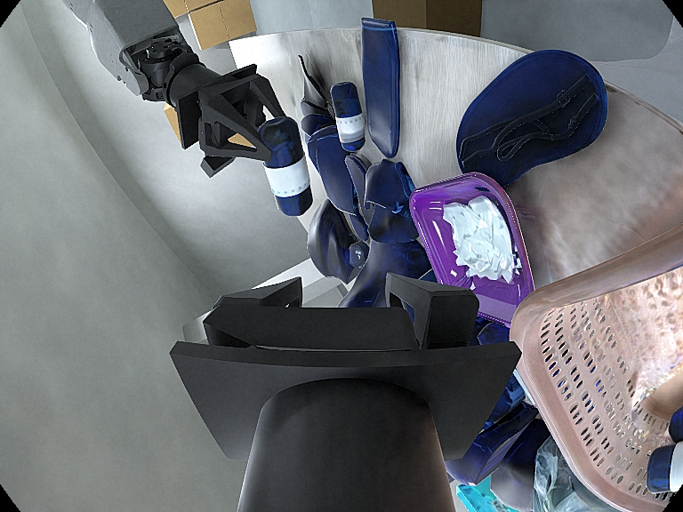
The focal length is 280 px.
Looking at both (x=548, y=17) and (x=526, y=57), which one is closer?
(x=526, y=57)

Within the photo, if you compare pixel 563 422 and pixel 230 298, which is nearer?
pixel 230 298

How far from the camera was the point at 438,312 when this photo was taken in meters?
0.095

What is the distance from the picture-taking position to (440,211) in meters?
0.375

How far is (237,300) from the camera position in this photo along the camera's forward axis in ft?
0.313

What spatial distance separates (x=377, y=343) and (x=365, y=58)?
1.299 ft

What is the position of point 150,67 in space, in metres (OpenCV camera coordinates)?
(-0.220, -0.218, 0.222)

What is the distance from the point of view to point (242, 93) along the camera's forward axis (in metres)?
0.240

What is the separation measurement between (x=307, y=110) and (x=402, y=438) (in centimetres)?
64.6

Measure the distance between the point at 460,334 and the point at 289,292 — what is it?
0.081m

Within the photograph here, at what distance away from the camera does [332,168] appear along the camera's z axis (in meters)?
0.614

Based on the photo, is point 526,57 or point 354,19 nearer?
point 526,57

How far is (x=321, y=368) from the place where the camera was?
6.8 centimetres

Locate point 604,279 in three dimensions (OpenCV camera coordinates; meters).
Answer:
(0.120, 0.011, 0.089)

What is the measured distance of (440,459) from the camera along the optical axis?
0.056 meters

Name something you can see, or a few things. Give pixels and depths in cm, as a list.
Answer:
- pink plastic basket [648, 342]: 13.6 cm
- banded roll [289, 196]: 26.9 cm
- dark blue cloth [387, 194]: 43.0 cm
- blue eye mask [521, 132]: 19.3 cm

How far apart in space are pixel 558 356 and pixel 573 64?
8.80 inches

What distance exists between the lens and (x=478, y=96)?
0.220 m
